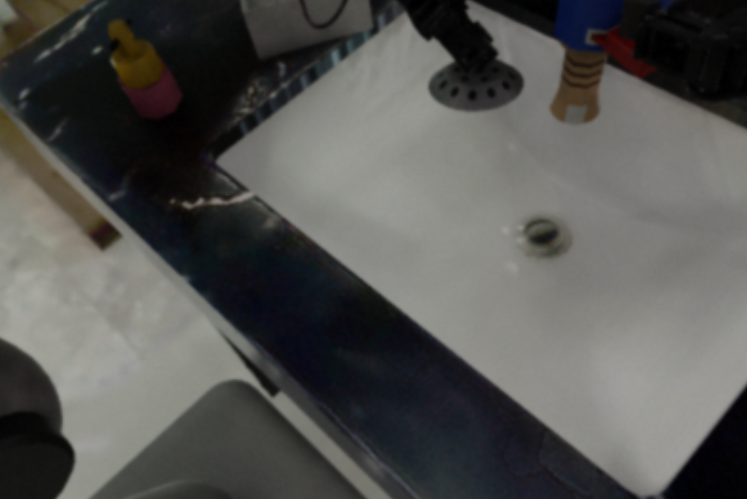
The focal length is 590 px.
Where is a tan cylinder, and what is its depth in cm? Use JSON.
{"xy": [571, 99], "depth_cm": 40.8}
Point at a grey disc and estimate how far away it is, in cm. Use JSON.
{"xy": [461, 97], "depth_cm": 45.3}
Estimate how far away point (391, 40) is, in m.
0.58
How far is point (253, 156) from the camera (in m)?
0.54
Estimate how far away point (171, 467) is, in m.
0.98
